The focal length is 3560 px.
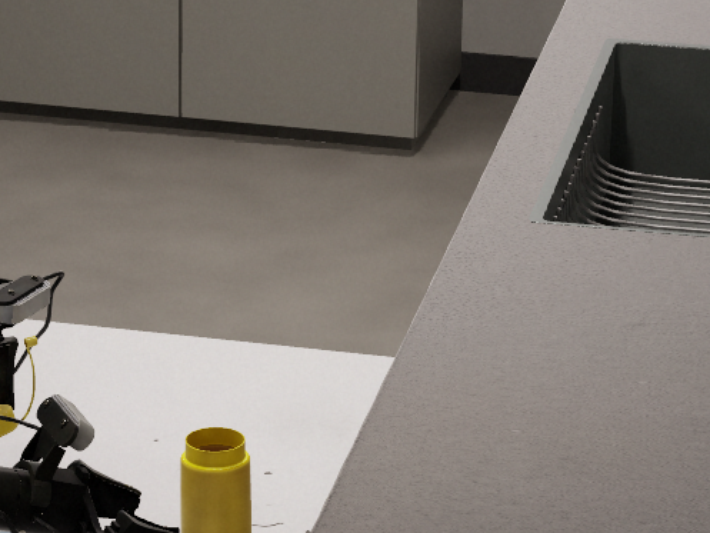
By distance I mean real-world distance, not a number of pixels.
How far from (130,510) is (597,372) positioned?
1.988 ft

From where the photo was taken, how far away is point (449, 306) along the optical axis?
12.520 feet

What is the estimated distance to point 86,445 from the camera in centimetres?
314.2

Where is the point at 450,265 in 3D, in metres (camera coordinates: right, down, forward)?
(0.106, -0.002, 3.933)

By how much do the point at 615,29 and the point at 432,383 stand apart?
4.166ft

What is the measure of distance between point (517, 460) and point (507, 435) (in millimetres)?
62

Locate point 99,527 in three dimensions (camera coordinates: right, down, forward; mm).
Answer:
(-225, 230, 3132)

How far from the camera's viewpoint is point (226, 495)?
10.524 ft

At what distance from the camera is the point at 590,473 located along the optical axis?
3415mm

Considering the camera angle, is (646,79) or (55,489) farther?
(646,79)

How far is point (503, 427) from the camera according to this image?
3514 mm

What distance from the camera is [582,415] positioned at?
3548 millimetres

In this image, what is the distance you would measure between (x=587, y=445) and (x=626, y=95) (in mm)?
1334

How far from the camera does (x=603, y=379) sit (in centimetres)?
363.5

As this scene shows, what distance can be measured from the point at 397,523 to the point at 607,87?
1.476m

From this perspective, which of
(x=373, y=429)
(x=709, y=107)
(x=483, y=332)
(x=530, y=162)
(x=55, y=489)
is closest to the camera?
(x=55, y=489)

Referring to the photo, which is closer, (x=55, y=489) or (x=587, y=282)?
(x=55, y=489)

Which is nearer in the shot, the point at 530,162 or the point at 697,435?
the point at 697,435

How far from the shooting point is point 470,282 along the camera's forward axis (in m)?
3.885

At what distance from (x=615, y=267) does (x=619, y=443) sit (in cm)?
48.4

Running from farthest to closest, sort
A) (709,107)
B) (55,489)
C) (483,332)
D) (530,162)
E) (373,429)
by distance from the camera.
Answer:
(709,107) > (530,162) > (483,332) > (373,429) > (55,489)

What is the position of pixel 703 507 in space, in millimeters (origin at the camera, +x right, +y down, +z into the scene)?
(328, 227, 3347)

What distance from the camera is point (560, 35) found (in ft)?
15.575
